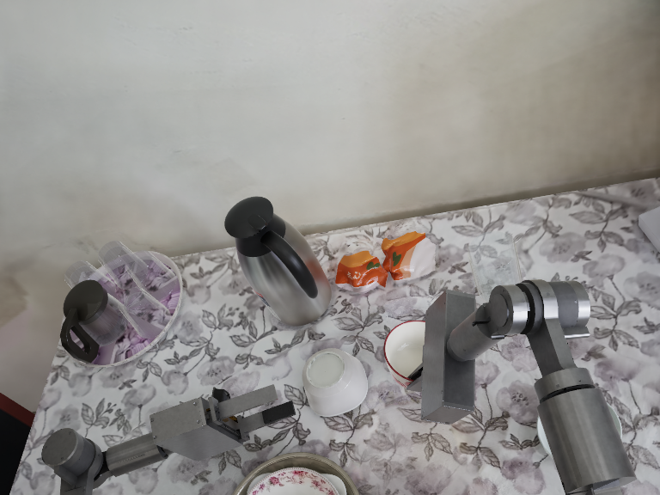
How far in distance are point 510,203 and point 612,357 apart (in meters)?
0.367

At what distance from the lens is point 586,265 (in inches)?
46.78

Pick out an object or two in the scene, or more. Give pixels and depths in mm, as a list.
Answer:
- steel thermos jug [295, 297]: 1226 mm
- small white bowl [325, 375]: 1151 mm
- round tray [115, 354]: 1402 mm
- orange snack packet [403, 261]: 1277 mm
- glass teapot [102, 326]: 1383 mm

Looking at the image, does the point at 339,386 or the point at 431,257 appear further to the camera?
the point at 431,257

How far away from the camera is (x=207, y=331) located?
1.367m

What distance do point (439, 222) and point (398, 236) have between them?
8.6cm

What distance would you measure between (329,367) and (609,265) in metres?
0.511

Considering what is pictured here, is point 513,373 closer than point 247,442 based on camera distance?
Yes

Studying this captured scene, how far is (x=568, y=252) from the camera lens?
1.215m

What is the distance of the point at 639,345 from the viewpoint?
1076mm

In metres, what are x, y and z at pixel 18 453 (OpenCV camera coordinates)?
(-0.688, 0.455, 1.512)

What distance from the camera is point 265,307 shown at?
135.7cm

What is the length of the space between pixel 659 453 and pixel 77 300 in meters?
1.075

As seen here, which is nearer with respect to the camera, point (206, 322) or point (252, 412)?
point (252, 412)

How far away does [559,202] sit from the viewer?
4.212 feet

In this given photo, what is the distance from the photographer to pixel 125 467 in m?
1.053

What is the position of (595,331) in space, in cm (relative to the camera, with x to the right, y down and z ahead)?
(43.1, 13.6, 111.2)

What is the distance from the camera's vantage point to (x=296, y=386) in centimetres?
122.7
